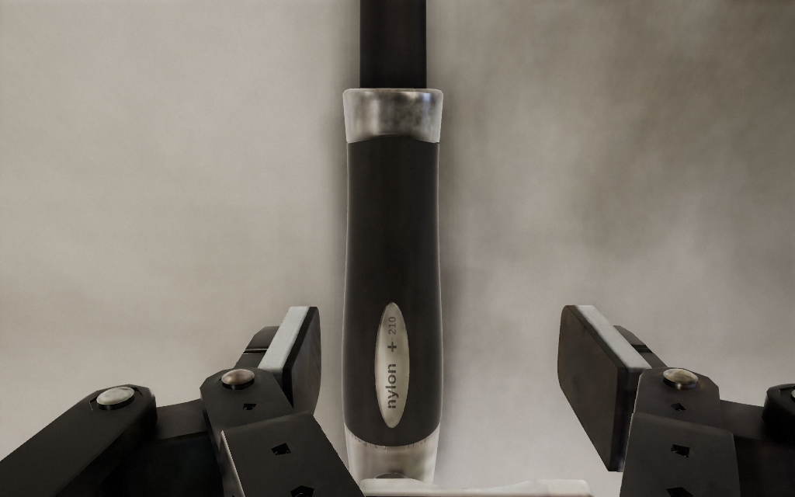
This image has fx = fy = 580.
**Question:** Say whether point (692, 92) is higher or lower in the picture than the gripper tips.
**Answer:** higher

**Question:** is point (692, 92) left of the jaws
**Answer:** no

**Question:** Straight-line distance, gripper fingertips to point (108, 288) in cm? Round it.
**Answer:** 10

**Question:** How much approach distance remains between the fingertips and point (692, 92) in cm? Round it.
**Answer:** 3

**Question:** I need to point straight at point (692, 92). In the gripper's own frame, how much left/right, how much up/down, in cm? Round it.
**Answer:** right 7 / up 6

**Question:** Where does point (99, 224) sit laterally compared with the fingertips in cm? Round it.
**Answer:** left 10

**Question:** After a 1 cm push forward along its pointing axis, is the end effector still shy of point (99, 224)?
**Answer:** yes

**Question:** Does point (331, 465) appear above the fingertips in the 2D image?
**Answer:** no

